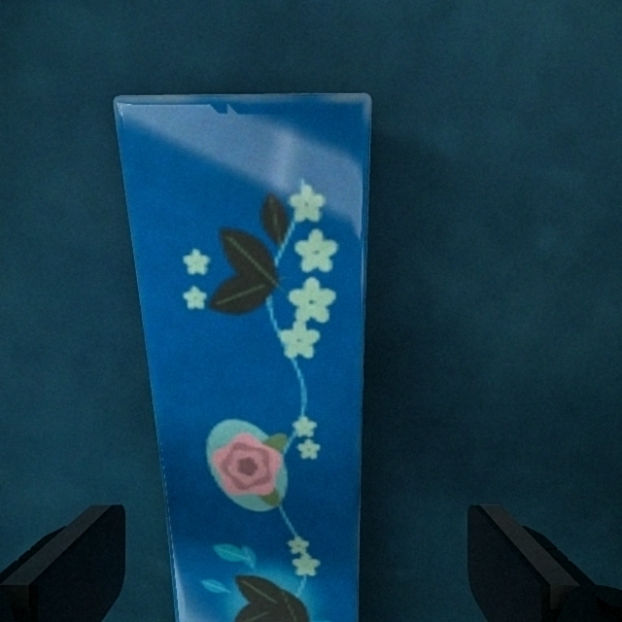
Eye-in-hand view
Prompt: How far into the scene is point x=208, y=488, counting from the camera? Use a full sentence.
Response: In this image, the depth of point x=208, y=488 is roughly 12 cm.

Prompt: From the camera, how far is the long blue box located at x=241, y=291? Use a full sentence.
Response: The distance from the camera to the long blue box located at x=241, y=291 is 10 cm.

Prompt: How far off is point x=259, y=507 from whoever took this picture? Use a full sentence.
Response: From where the picture was taken, point x=259, y=507 is about 12 cm away.

